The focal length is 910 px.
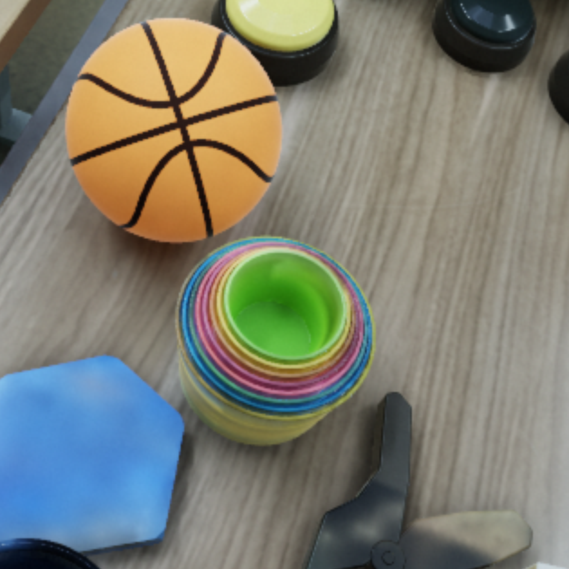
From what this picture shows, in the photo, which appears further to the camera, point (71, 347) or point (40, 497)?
point (71, 347)

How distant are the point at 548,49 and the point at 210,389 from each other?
1.237ft

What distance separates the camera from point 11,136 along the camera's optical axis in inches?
56.40

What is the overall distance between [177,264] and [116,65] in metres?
0.119

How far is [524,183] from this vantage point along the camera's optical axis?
1.865ft

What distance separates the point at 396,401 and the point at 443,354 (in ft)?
0.174

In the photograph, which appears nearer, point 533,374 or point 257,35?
point 533,374

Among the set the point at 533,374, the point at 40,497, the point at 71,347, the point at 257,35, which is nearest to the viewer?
the point at 40,497

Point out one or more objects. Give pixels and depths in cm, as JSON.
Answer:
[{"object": "spring clamp", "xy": [495, 539], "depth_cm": 44.0}, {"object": "orange basketball", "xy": [212, 134], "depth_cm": 41.7}]

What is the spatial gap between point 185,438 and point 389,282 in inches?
5.81

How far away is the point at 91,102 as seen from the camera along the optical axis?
0.424m

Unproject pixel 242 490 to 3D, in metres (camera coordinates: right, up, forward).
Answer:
(-0.020, -0.099, 0.444)

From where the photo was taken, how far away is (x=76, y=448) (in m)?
0.424

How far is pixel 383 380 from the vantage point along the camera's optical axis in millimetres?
486

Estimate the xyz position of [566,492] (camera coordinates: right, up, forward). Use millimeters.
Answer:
(145, -106, 477)

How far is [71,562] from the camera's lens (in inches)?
12.53

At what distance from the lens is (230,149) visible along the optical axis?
1.386 ft

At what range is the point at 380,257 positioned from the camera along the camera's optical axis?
0.522m
